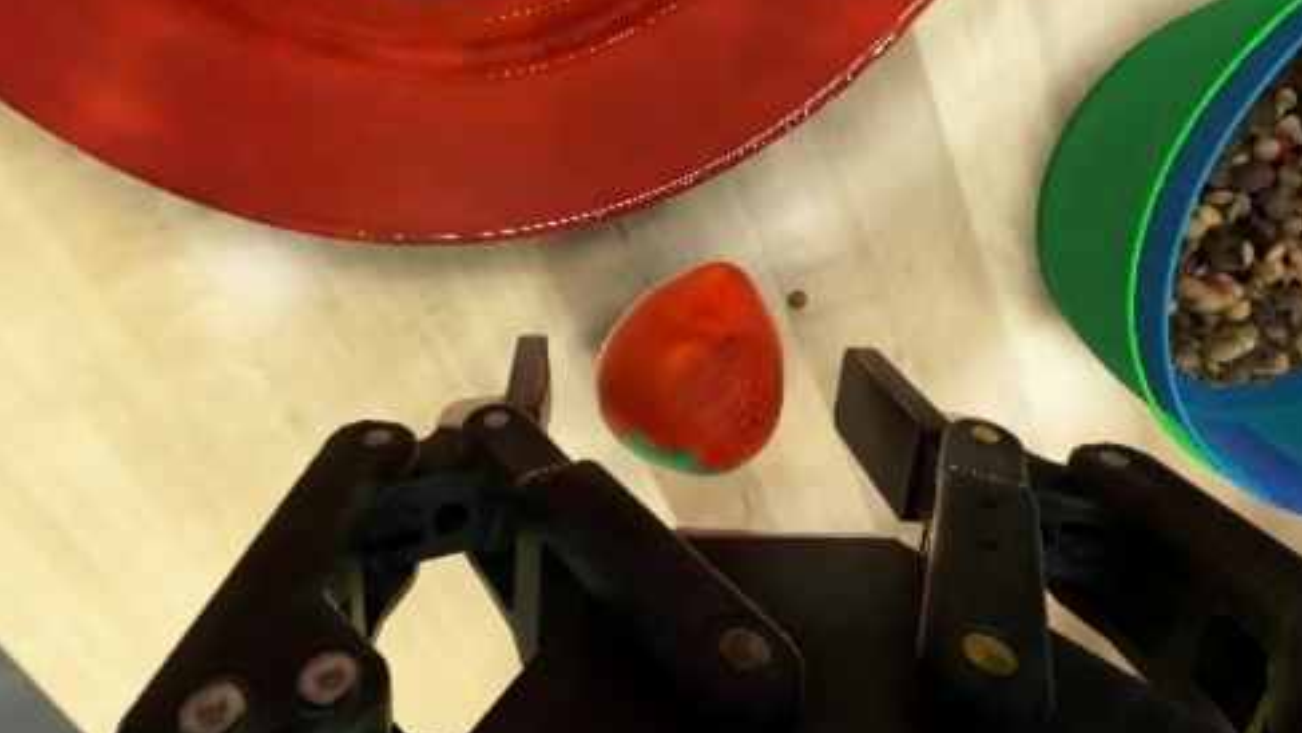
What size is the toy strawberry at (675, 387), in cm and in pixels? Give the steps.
Real size ≈ 4.4 cm
Opposite edges: (604, 423), (780, 335)
Size in pixels = √((780 - 604)² + (423 - 335)²) = 197 px
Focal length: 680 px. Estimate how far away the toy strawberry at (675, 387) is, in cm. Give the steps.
Depth = focal length · real size / size in pixels = 680 · 4.4 / 197 = 15.2 cm
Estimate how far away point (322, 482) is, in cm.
9.6
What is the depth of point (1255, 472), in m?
0.147
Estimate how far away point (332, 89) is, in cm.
14.5
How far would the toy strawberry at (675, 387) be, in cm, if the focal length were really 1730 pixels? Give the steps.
Depth = focal length · real size / size in pixels = 1730 · 4.4 / 197 = 38.6 cm
